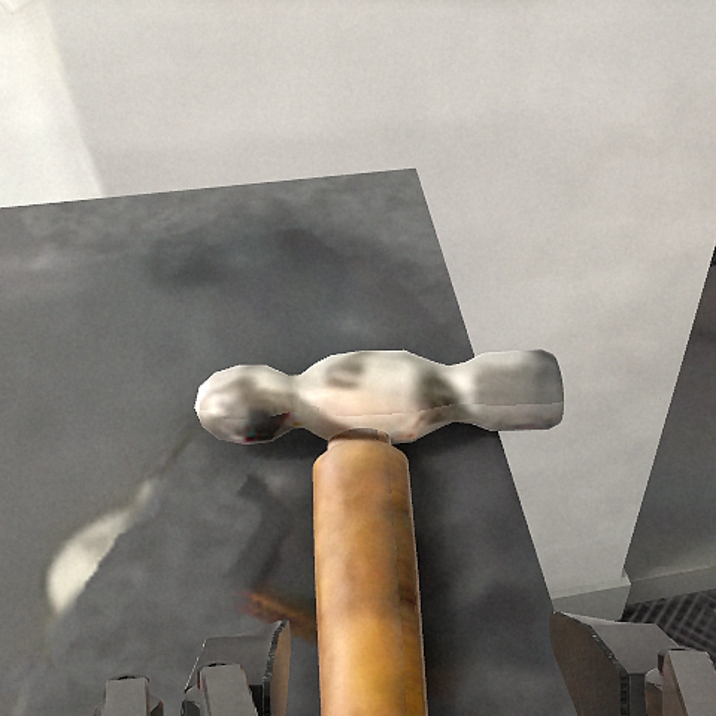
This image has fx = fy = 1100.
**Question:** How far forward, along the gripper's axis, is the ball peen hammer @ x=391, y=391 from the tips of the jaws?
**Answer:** 0.085 m

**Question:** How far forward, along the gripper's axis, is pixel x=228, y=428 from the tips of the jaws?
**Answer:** 0.085 m

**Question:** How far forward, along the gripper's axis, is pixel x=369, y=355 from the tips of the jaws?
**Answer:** 0.093 m

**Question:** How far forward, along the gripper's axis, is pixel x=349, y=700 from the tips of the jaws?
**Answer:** 0.019 m

